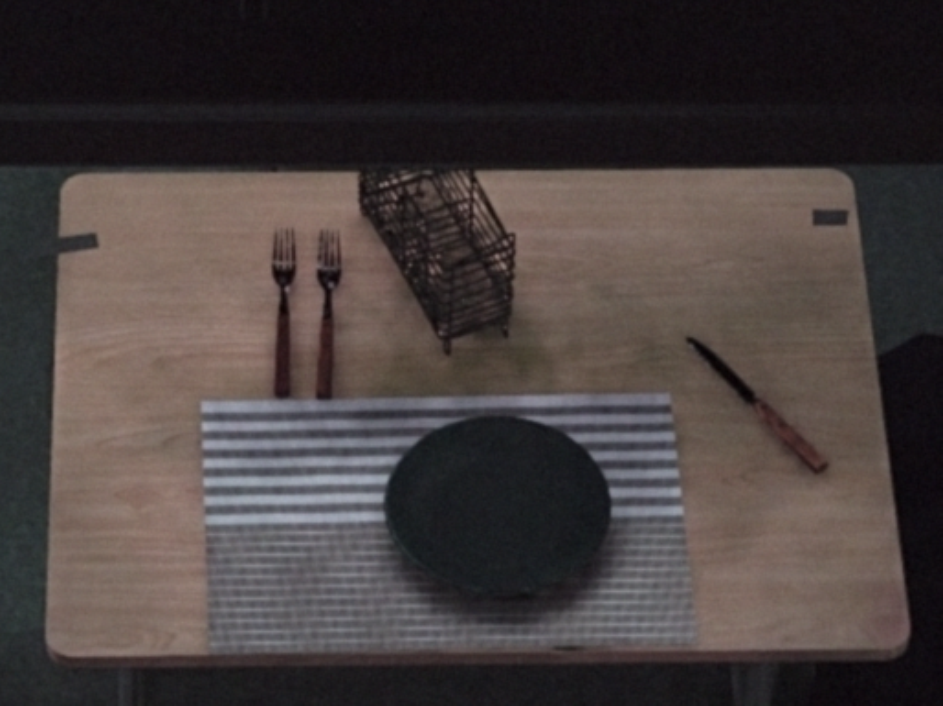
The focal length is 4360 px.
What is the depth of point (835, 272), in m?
4.303
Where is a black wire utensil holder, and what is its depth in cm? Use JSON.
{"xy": [433, 323], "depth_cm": 421.1}
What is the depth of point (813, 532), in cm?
408.9
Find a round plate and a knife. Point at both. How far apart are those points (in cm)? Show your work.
Round plate: pixel (518, 474), depth ≈ 411.9 cm
Knife: pixel (813, 461), depth ≈ 413.2 cm
Offset in the image plane ≈ 28.1 cm
Depth offset = 413.2 − 411.9 = 1.3 cm
Total distance = √(offset in the image plane² + depth offset²) = √(28.1² + 1.3²) = 28.1 cm
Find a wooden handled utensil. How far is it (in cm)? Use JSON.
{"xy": [325, 340], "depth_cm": 422.4}
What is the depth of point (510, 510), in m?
4.090
